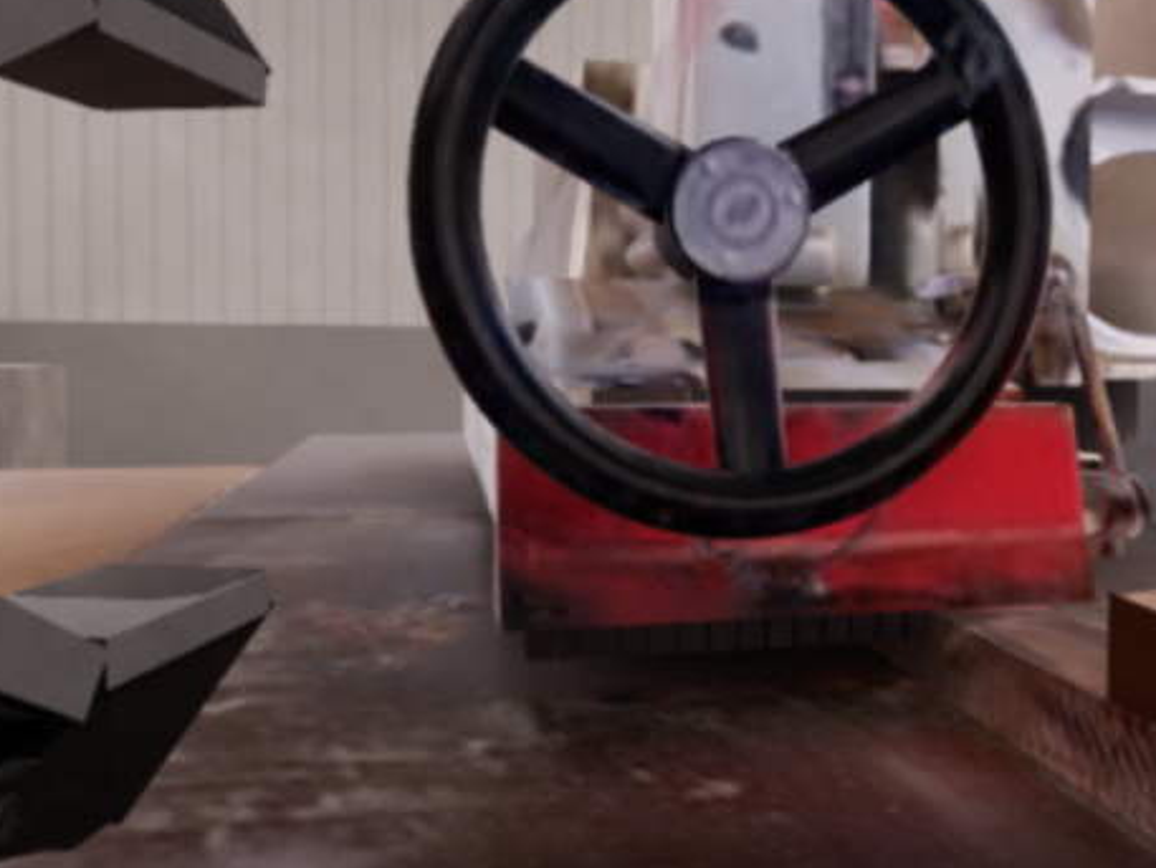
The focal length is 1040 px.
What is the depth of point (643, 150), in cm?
35.8
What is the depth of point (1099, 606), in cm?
58.4
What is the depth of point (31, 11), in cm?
10.5
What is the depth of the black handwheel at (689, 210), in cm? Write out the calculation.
Physical size ≈ 22.2 cm
Endpoints: (405, 210), (1054, 210)
Size in the image = 1054 - 405 = 649 px
Distance from the camera = focal length * physical size / size in the image = 1040 * 22.2 / 649 = 35.6 cm
